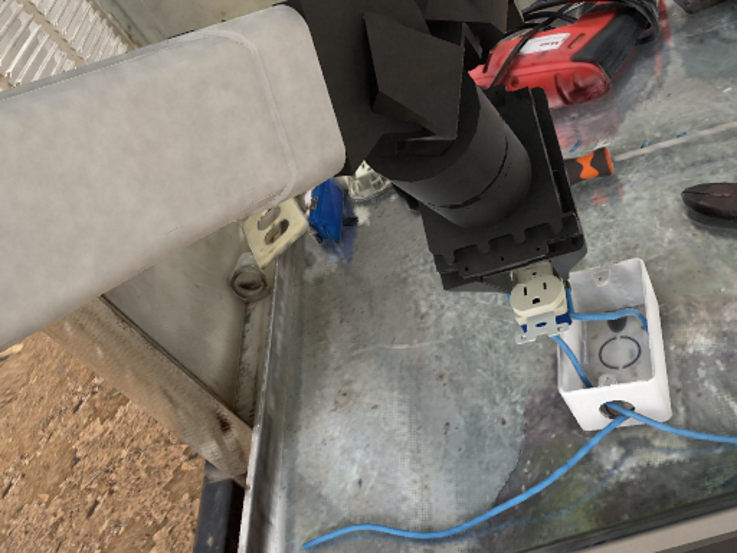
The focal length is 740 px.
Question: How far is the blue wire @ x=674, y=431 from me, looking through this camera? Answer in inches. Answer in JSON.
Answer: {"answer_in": 17.6}

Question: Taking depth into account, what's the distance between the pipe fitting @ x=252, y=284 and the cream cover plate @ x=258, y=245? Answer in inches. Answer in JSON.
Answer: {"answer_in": 1.7}

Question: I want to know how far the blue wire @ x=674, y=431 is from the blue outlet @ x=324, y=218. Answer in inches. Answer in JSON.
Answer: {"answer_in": 16.9}

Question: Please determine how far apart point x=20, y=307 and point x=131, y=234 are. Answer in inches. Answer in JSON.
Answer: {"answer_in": 1.3}

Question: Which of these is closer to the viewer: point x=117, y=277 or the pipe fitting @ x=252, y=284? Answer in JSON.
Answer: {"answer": "point x=117, y=277"}

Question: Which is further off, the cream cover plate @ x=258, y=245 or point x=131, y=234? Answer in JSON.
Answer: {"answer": "cream cover plate @ x=258, y=245"}

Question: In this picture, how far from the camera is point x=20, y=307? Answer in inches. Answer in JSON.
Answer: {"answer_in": 6.7}

